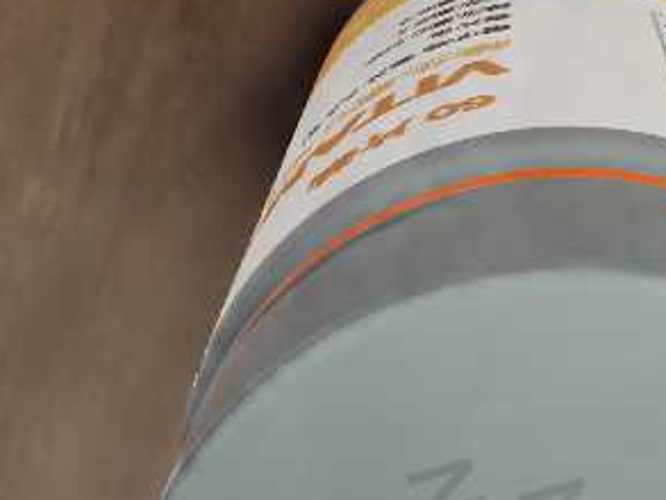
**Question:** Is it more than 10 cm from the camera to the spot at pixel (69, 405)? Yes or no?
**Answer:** yes

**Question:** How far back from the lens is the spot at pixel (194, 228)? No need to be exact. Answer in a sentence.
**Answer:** The camera sees the spot at pixel (194, 228) at a depth of 21 cm.

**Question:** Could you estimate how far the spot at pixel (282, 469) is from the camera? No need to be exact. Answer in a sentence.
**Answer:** The spot at pixel (282, 469) sits 10 cm from the camera.

